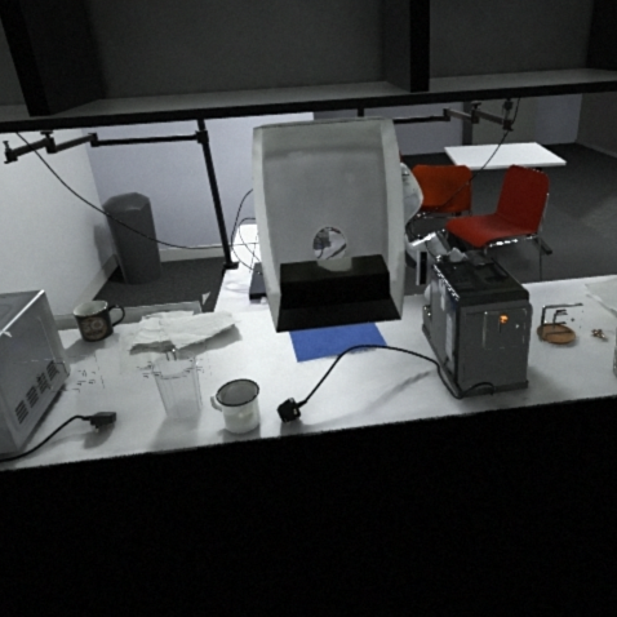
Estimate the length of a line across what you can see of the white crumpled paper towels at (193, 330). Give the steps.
Actual size ≈ 18.9 cm
Endpoints: (169, 338), (233, 318)
Apparent size = √((233 - 169)² + (338 - 318)²) = 67 px
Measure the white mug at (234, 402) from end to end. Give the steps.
Actual size ≈ 11.4 cm
Endpoints: (234, 379), (236, 432)
Apparent size = √((236 - 234)² + (432 - 379)²) = 53 px
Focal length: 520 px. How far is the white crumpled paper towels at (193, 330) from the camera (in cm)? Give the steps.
Distance = focal length × actual size / apparent size = 520 × 18.9 / 67 = 146.7 cm
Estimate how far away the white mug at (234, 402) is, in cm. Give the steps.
Distance = focal length × actual size / apparent size = 520 × 11.4 / 53 = 111.8 cm
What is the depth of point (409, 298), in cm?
164.8
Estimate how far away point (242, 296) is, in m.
2.046
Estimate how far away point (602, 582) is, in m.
1.438
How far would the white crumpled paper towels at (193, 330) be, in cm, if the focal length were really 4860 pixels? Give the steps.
Distance = focal length × actual size / apparent size = 4860 × 18.9 / 67 = 1371.0 cm
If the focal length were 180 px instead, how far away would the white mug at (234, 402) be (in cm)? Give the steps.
Distance = focal length × actual size / apparent size = 180 × 11.4 / 53 = 38.7 cm
